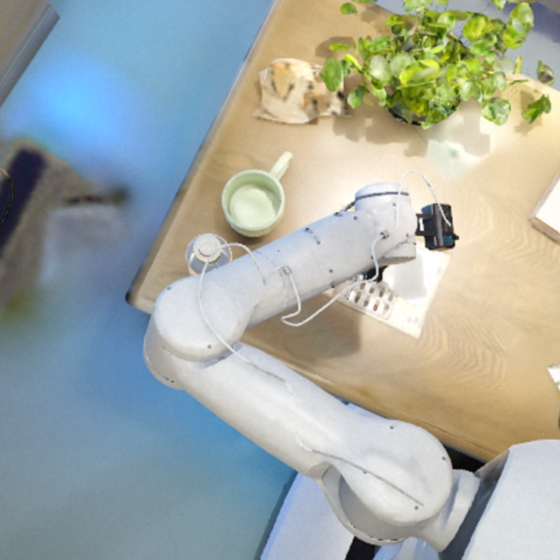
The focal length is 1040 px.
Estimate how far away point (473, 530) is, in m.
1.113
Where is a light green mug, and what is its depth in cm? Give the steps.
Pixel: (249, 205)
Edge pixels: (224, 186), (284, 197)
Apparent size = √((284 - 224)² + (197 - 186)²) = 61 px
Physical size ≈ 9.9 cm
Depth = focal length × physical size / apparent size = 1040 × 9.9 / 61 = 168.8 cm
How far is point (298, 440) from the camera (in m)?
1.136
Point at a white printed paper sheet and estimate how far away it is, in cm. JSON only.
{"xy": [412, 319], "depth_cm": 176.3}
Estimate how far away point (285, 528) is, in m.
2.059
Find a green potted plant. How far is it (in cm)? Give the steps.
Pixel: (429, 58)
Edge pixels: (322, 64), (522, 64)
Apparent size = 522 - 322 = 200 px
Physical size ≈ 31.1 cm
Depth = focal length × physical size / apparent size = 1040 × 31.1 / 200 = 161.7 cm
